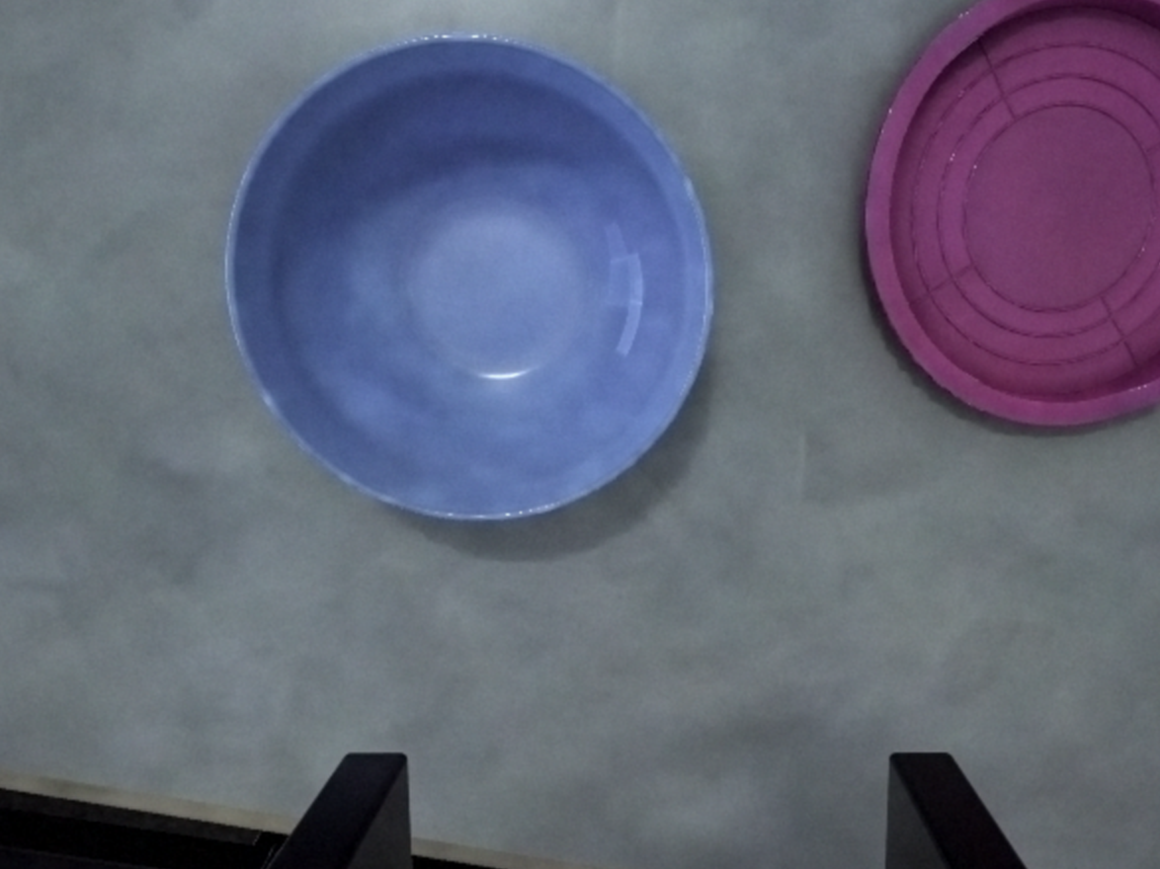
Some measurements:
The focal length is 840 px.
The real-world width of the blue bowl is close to 6.0 inches.
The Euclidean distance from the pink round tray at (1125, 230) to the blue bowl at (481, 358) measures 10.8 inches.
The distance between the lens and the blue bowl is 13.2 inches.
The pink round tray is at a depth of 13.9 inches.
